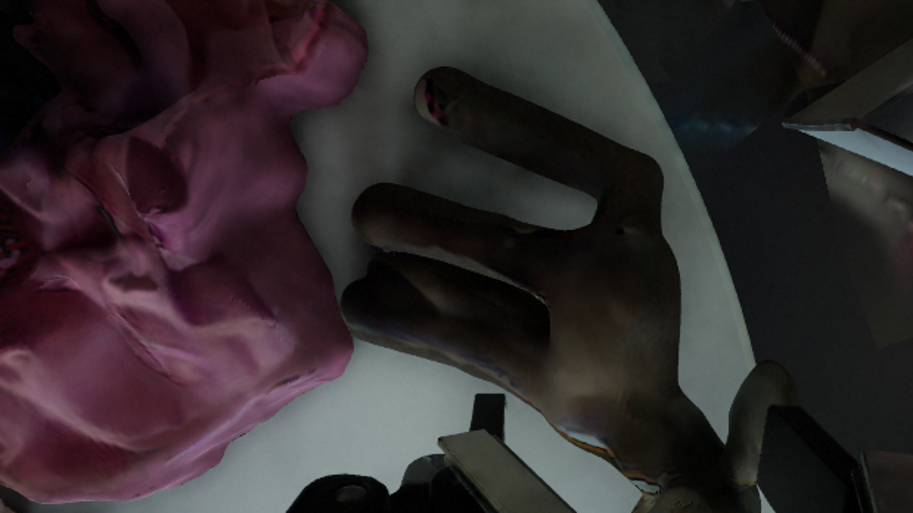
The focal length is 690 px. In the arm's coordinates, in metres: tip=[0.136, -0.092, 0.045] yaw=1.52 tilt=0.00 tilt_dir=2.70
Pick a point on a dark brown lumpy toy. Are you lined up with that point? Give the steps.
Dark brown lumpy toy: pixel (593, 375)
Spot straight below the gripper: (600, 359)
Error right in the image ≈ -0.002 m
Error up in the image ≈ -0.007 m
Image right, in the arm's axes = (cos(yaw), sin(yaw)) = (cos(1.52), sin(1.52)) = (0.051, 0.999)
Image up, in the arm's axes = (-sin(yaw), cos(yaw)) = (-0.999, 0.051)
Move = error right × image right + error up × image up = -0.002 × (0.051, 0.999) + (-0.007) × (-0.999, 0.051) = (0.007, -0.002) m
New position = tip + move = (0.136, -0.092) + (0.007, -0.002) = (0.143, -0.094) m
Length of the move = √(0.007² + (-0.002)²) = 0.007 m
Lined up (within 0.02 m)? 0.007 < 0.02, so yes
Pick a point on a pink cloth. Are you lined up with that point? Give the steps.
Pink cloth: pixel (86, 254)
Spot straight below the gripper: (600, 359)
Error right in the image ≈ -0.174 m
Error up in the image ≈ 0.021 m
Image right, in the arm's axes = (cos(yaw), sin(yaw)) = (cos(1.52), sin(1.52)) = (0.051, 0.999)
Image up, in the arm's axes = (-sin(yaw), cos(yaw)) = (-0.999, 0.051)
Move = error right × image right + error up × image up = -0.174 × (0.051, 0.999) + 0.021 × (-0.999, 0.051) = (-0.030, -0.173) m
New position = tip + move = (0.136, -0.092) + (-0.030, -0.173) = (0.106, -0.265) m
Length of the move = √((-0.030)² + (-0.173)²) = 0.176 m
Lined up (within 0.02 m)? 0.176 ≥ 0.02, so no
